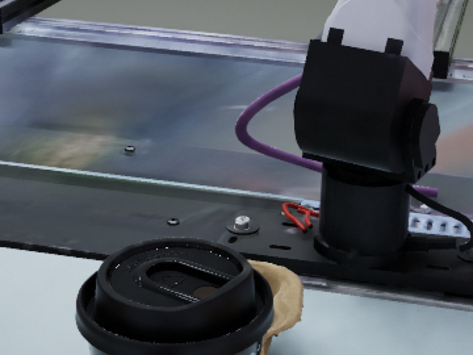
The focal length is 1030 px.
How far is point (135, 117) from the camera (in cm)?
98.0
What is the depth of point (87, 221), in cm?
76.8
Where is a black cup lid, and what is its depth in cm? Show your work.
Position in the image: (121, 308)
Edges: (76, 308), (273, 294)
Apparent size = √((273 - 76)² + (308 - 294)²) = 197 px
Physical size ≈ 8.9 cm
Depth = focal length · physical size / apparent size = 1030 · 8.9 / 197 = 46.5 cm
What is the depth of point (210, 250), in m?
0.494
